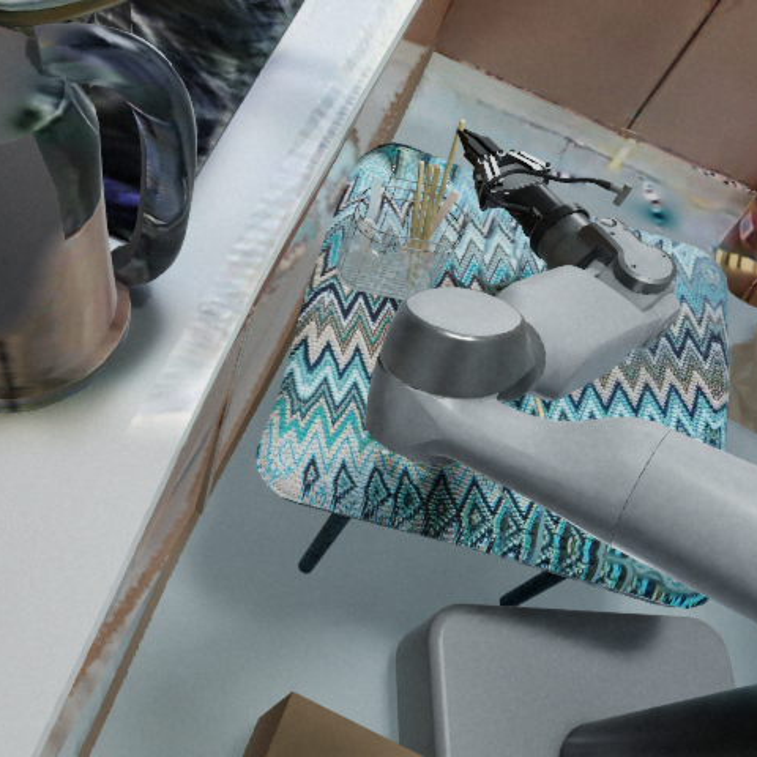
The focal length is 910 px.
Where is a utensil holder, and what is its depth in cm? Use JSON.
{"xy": [410, 278], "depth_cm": 125.2}
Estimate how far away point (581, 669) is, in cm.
134.2
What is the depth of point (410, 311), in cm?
64.3
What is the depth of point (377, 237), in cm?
128.3
